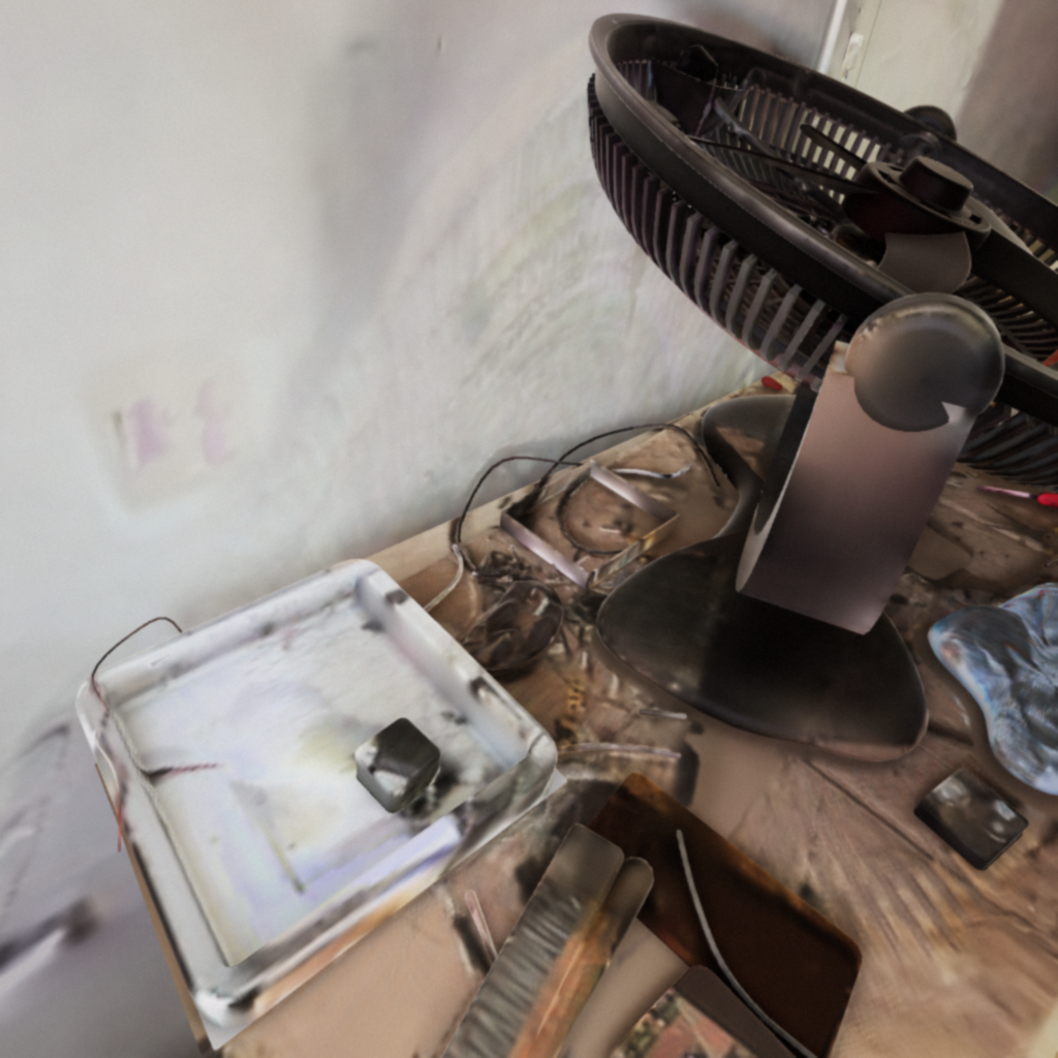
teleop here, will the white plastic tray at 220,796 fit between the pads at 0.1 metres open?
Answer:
no
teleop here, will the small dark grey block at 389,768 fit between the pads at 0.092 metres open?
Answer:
yes
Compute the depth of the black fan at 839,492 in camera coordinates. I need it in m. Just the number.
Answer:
0.364
